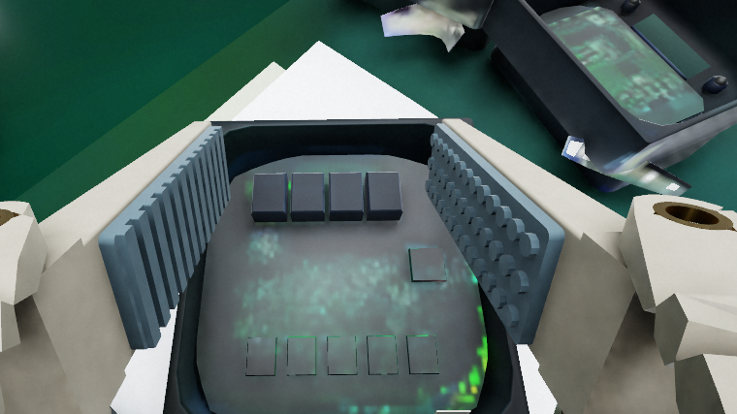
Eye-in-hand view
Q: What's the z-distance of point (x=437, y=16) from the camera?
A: Point (x=437, y=16) sits about 19.3 cm away.
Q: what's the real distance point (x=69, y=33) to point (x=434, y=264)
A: I'd say 23.1 cm.
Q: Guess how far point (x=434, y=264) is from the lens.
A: Depth: 11.9 cm.
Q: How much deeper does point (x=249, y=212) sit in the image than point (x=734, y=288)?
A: Around 8.9 cm, I think.
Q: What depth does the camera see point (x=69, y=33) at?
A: About 20.0 cm.
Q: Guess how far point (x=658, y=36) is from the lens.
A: That's 23.3 cm.
